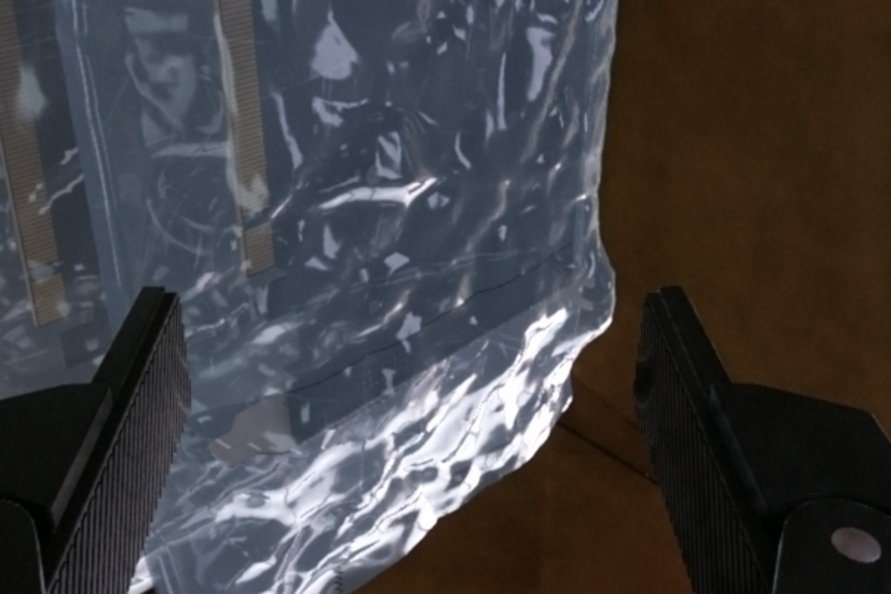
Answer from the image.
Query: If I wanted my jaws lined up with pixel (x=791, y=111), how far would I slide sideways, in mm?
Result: right: 91
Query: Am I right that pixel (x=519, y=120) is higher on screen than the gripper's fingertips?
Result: yes
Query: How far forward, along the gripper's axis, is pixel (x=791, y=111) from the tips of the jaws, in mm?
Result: 102
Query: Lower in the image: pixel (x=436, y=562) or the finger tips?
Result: pixel (x=436, y=562)
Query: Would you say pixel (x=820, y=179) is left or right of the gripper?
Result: right
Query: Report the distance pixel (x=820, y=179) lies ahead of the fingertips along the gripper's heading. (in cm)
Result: 9.5
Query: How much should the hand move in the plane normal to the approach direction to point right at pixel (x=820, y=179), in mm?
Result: right: 98; down: 19
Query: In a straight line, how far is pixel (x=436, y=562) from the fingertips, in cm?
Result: 16.0
